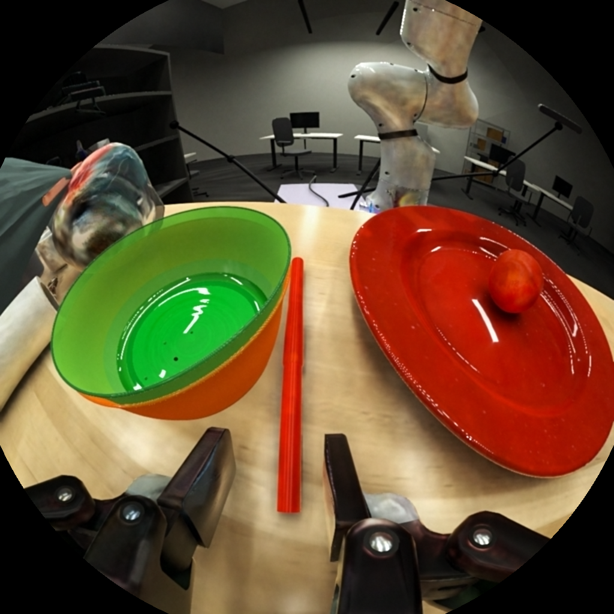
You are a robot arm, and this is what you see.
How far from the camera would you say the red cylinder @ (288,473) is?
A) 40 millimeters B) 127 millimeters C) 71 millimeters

C

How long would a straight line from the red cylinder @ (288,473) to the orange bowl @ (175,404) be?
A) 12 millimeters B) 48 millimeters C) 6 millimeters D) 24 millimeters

B

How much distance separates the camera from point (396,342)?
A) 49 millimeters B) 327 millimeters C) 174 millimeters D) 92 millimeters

D

